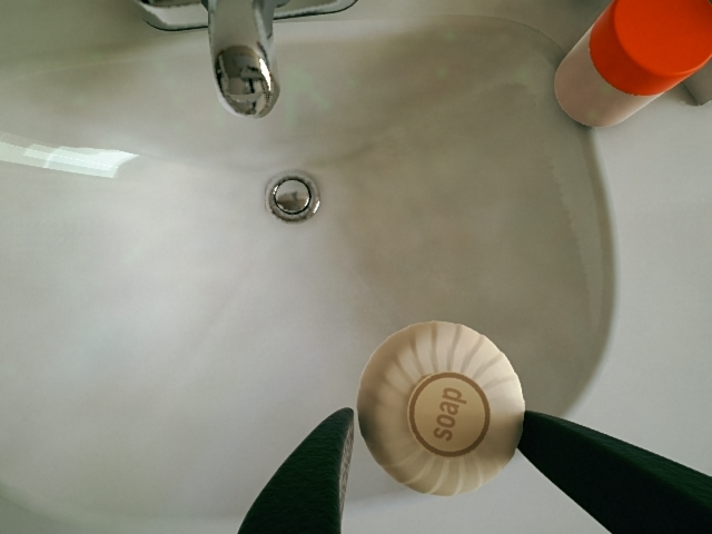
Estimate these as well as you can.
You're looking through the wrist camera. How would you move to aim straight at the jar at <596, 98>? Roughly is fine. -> 4 inches right; 6 inches up
